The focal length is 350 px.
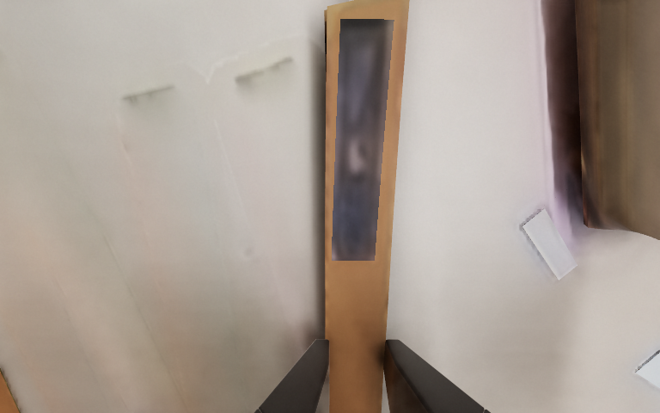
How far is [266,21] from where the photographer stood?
8.6 cm

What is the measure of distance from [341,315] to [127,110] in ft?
0.260

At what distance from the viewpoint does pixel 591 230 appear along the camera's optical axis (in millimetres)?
104

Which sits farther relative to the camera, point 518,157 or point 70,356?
point 70,356

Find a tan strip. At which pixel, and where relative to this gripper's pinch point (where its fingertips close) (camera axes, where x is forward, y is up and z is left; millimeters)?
[351,35], offset (-30, 76, 4)

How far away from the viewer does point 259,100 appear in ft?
0.302

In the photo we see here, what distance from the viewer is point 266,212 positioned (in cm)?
10.3

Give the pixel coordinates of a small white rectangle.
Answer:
(540, 231)

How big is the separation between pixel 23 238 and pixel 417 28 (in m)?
0.128

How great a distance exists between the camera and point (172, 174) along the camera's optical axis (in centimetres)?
9.9

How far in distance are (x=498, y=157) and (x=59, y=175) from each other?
0.123 meters

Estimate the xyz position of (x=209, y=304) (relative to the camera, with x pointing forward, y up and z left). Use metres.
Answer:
(0.114, -0.032, 0.039)

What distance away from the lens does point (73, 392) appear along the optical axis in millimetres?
127

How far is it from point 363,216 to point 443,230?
3.3 centimetres

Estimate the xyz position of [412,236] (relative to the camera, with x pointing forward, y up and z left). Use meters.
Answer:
(0.105, -0.009, -0.025)

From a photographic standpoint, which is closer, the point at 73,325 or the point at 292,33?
the point at 292,33

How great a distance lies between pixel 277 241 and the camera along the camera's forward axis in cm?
10.6

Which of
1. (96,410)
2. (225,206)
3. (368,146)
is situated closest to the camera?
(368,146)

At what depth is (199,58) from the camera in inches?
3.49
